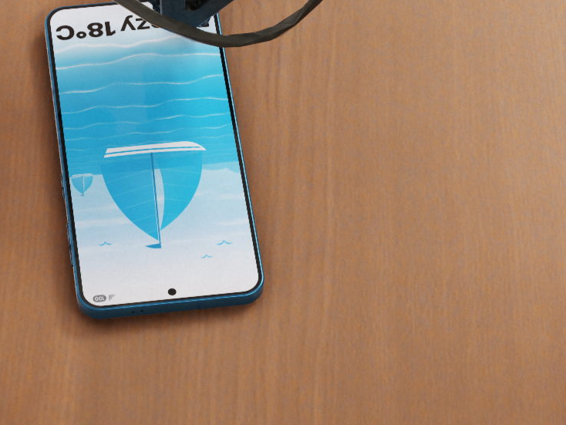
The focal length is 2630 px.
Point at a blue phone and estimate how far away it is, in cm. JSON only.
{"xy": [160, 183], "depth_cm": 108.6}
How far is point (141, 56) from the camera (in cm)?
112.8
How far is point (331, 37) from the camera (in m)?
1.144
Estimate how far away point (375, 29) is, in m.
1.146
